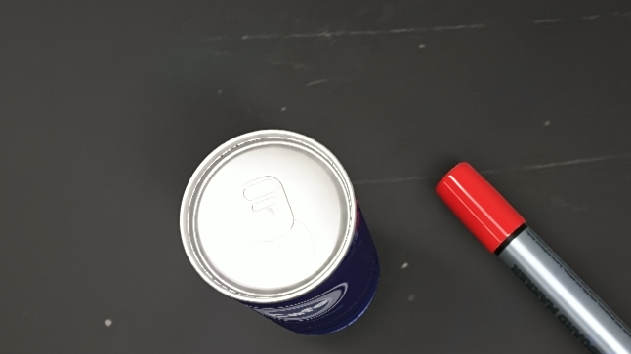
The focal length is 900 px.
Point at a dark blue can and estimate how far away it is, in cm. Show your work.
Pixel: (321, 258)
Opposite edges: (244, 305), (330, 152)
Size in the image = √((330 - 244)² + (305 - 152)²) = 176 px
Real size ≈ 5.0 cm
Distance from the camera = focal length × real size / size in the image = 900 × 5.0 / 176 = 25.6 cm
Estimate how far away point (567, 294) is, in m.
0.331
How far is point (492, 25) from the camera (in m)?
0.386
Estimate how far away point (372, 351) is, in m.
0.347
